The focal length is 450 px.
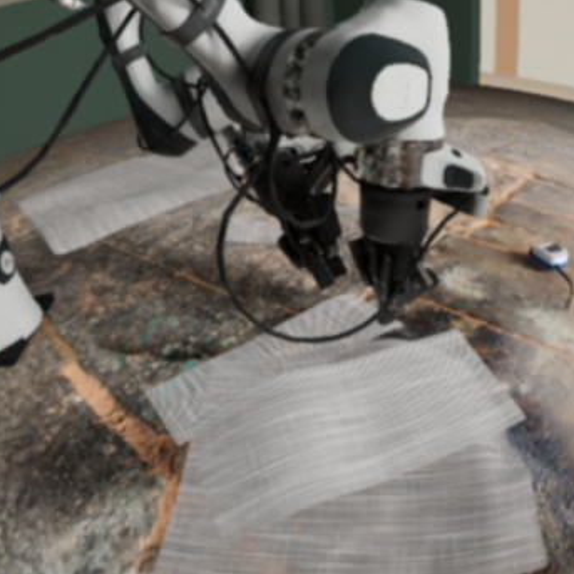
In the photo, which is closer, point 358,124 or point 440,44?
point 358,124

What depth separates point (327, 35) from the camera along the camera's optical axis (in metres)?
0.298

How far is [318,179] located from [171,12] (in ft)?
1.267

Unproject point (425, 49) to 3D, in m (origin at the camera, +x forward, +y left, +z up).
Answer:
(0.331, -0.113, 0.203)

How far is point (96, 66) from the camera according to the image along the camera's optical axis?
0.924ft

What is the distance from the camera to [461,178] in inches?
15.48

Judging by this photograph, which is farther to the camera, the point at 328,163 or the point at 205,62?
the point at 328,163

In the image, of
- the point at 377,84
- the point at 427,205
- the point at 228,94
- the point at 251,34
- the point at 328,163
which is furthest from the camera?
the point at 328,163

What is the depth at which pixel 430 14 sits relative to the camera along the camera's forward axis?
12.61 inches

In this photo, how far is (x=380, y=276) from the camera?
50.2 cm

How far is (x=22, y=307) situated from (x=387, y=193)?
0.528 m

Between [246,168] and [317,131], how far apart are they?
0.278 meters

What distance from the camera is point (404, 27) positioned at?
313mm

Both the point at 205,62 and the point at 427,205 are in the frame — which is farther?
the point at 427,205

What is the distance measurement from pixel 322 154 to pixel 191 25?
1.135 ft

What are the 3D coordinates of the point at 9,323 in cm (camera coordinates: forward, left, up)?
(56.3, 40.3, -4.3)

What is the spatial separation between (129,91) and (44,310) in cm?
36.8

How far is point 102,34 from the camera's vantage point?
47.2cm

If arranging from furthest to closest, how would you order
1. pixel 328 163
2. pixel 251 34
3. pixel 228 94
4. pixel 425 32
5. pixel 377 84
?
1. pixel 328 163
2. pixel 228 94
3. pixel 251 34
4. pixel 425 32
5. pixel 377 84

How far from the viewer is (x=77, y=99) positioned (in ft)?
0.912

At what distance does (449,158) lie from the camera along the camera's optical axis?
0.389 metres

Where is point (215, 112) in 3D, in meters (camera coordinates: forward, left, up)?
(0.531, 0.091, 0.219)

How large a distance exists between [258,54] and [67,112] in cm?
15.6
